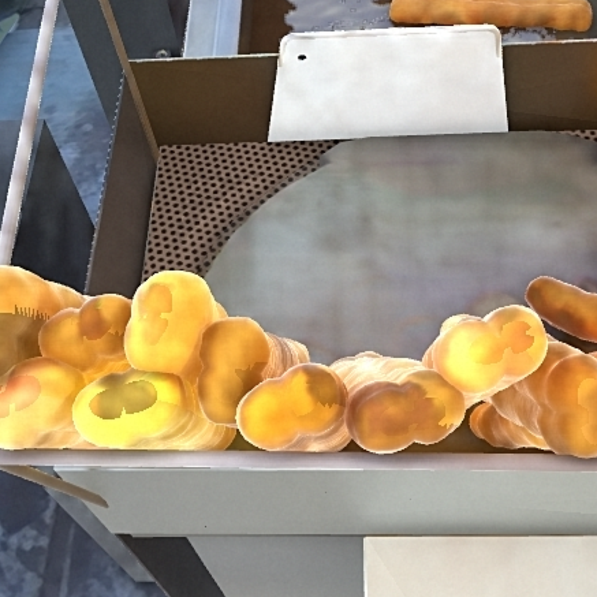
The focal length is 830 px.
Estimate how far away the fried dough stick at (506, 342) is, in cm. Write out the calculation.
True size ≈ 3.8 cm
Edge pixels: (442, 376), (542, 323)
Apparent size = sqrt((542 - 442)^2 + (376 - 323)^2) = 113 px
Distance from the camera = focal length * true size / apparent size = 830 * 3.8 / 113 = 27.9 cm
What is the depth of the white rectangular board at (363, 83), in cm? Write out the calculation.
True size ≈ 16.1 cm
Edge pixels: (274, 88), (503, 77)
Apparent size = sqrt((503 - 274)^2 + (88 - 77)^2) = 229 px
Distance from the camera = focal length * true size / apparent size = 830 * 16.1 / 229 = 58.4 cm
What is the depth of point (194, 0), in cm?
76.4
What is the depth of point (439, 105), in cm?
60.6
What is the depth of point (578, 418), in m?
0.294
